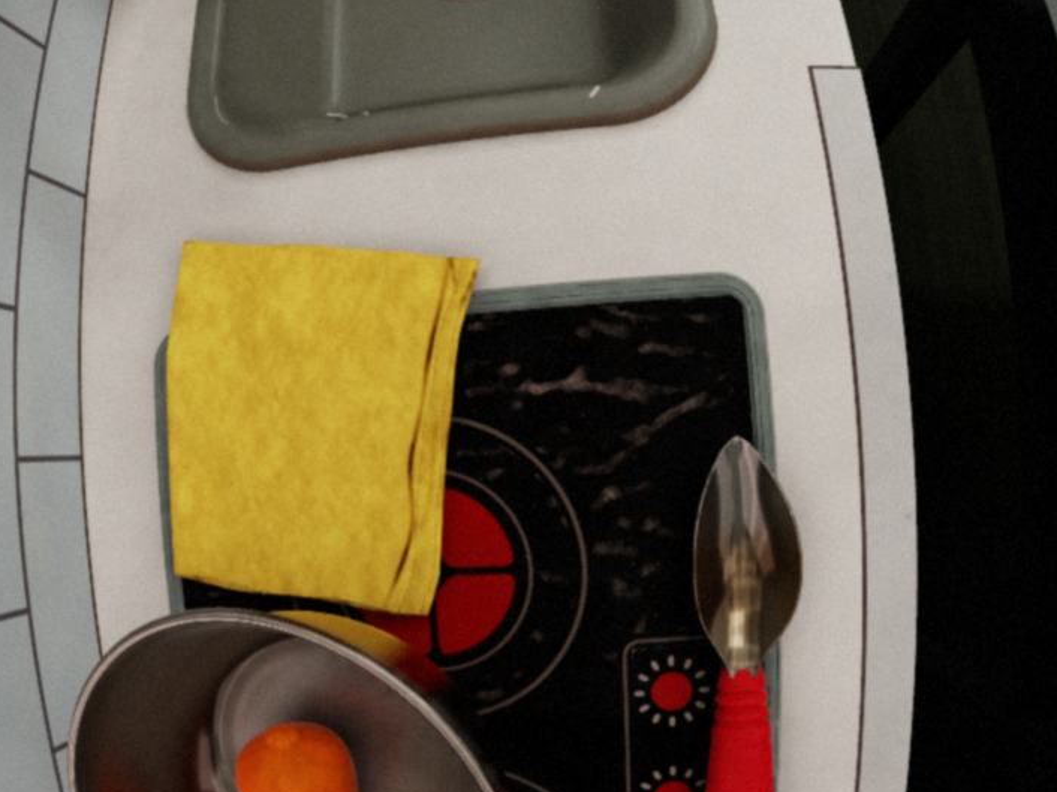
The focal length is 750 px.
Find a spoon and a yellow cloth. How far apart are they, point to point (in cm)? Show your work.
Spoon: pixel (744, 559), depth ≈ 20.7 cm
Yellow cloth: pixel (334, 467), depth ≈ 21.9 cm
Offset across the image ≈ 12.3 cm
Depth offset = 21.9 − 20.7 = 1.2 cm
Straight-line distance = √(offset across the image² + depth offset²) = √(12.3² + 1.2²) = 12.4 cm
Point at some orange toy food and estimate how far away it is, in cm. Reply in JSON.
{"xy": [280, 771], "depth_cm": 16.3}
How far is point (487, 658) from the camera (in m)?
0.219
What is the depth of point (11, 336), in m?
0.210
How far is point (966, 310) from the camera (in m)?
0.688
